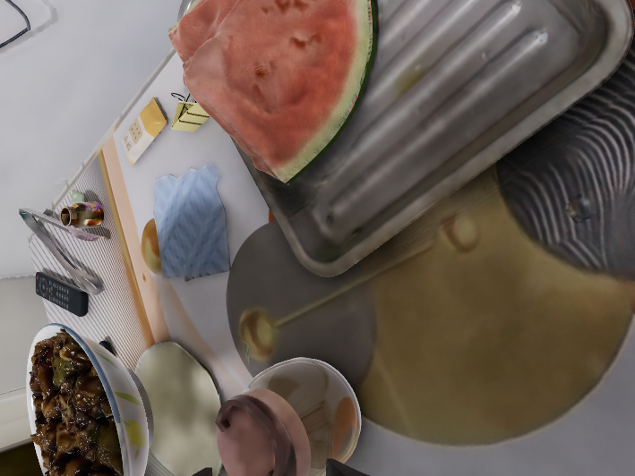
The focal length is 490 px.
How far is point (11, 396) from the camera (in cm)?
117.5
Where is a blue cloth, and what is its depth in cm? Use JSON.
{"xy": [179, 225], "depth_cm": 60.9}
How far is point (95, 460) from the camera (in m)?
0.36
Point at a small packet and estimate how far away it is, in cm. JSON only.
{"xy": [137, 139], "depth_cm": 63.7}
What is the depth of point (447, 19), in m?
0.38
